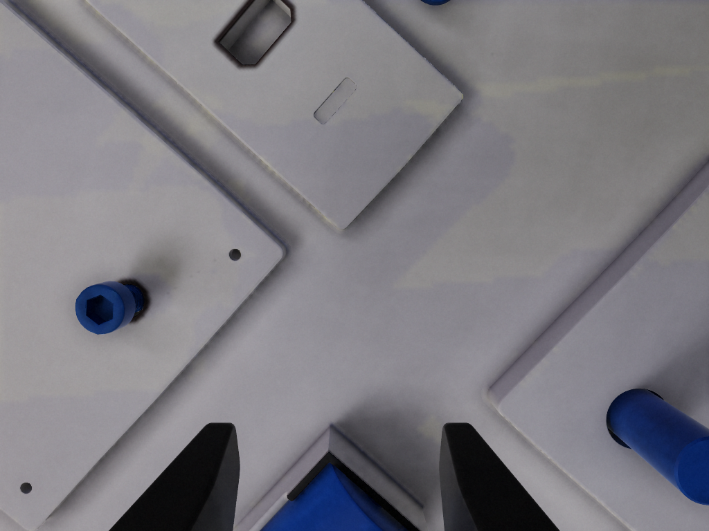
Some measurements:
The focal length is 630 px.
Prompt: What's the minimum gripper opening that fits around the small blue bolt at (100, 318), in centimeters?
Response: Approximately 1.2 centimeters.

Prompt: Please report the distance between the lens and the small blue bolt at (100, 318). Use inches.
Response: Approximately 6.3 inches.

